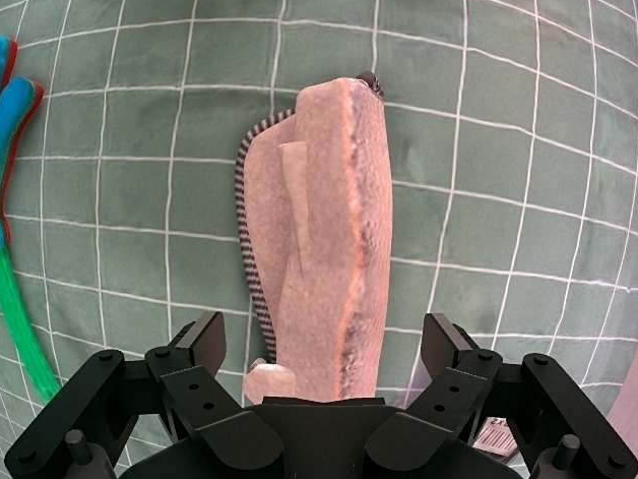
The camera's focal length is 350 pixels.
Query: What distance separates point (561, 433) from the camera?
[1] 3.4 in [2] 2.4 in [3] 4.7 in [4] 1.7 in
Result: 2
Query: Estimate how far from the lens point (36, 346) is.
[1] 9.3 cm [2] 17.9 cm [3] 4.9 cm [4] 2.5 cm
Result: 2
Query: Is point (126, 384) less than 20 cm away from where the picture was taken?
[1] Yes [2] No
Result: 1
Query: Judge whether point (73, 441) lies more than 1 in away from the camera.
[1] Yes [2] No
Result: 1
